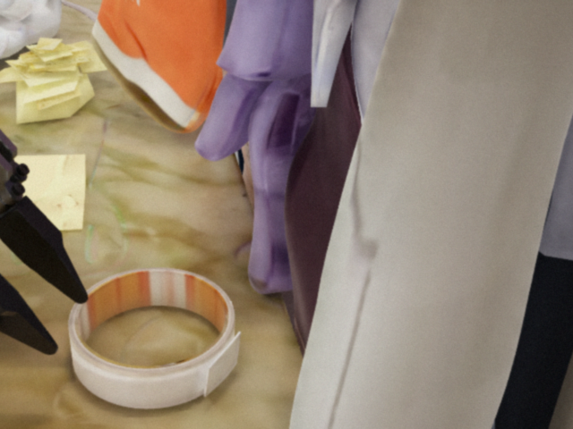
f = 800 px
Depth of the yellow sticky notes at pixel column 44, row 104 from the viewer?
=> 648 mm.
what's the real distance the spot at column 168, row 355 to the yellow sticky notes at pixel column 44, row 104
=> 303 mm.
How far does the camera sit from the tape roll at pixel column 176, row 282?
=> 456 mm.
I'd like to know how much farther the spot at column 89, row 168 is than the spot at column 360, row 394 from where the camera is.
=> 365 mm.
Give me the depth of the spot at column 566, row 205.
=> 338 mm.
